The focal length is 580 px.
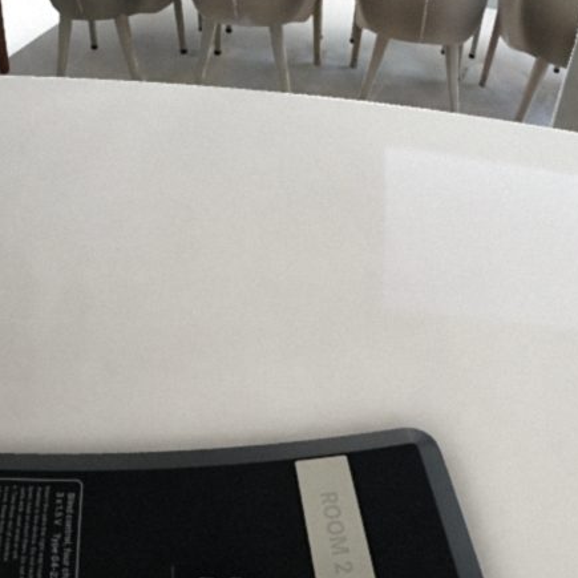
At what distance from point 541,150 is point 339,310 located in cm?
17.0

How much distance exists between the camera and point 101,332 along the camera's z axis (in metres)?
0.18

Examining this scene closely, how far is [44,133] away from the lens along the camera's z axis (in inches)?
10.82

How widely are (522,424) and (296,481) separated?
0.07 m

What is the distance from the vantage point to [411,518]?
129mm

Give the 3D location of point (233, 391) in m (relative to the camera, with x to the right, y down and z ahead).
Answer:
(-0.016, 0.030, 0.169)

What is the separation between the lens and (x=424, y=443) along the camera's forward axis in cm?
14.7

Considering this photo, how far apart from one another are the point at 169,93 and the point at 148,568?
26.5 centimetres

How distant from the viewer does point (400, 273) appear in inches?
8.30

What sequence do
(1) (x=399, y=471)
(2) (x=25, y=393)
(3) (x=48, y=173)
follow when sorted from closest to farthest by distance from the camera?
(1) (x=399, y=471)
(2) (x=25, y=393)
(3) (x=48, y=173)

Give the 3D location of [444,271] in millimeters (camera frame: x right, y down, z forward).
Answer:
(58, -6, 212)

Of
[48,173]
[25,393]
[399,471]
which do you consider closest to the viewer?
[399,471]

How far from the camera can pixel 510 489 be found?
0.15m

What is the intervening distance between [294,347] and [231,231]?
2.44 inches

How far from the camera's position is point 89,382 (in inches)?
6.55

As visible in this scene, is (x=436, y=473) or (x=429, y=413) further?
(x=429, y=413)

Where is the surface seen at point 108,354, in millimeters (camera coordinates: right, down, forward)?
(-56, 21, 175)

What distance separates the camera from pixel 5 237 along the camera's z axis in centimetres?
21.2

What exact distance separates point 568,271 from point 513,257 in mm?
24

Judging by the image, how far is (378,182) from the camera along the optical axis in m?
0.25

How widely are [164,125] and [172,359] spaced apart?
6.06 inches
